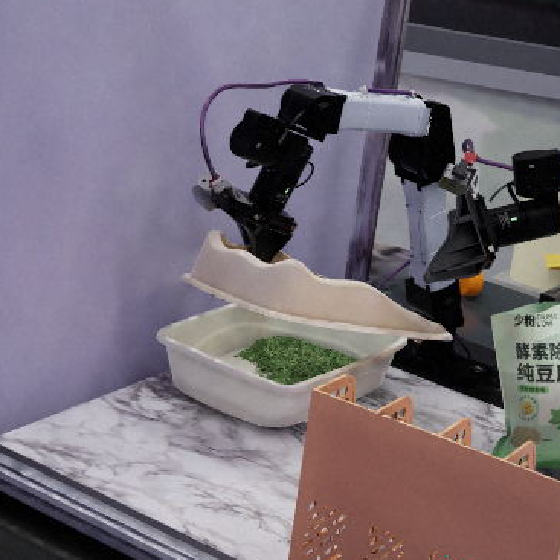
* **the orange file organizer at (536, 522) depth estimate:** 1.7m
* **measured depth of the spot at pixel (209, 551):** 2.0m
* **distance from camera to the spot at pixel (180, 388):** 2.4m
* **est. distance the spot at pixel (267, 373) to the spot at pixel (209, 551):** 0.6m
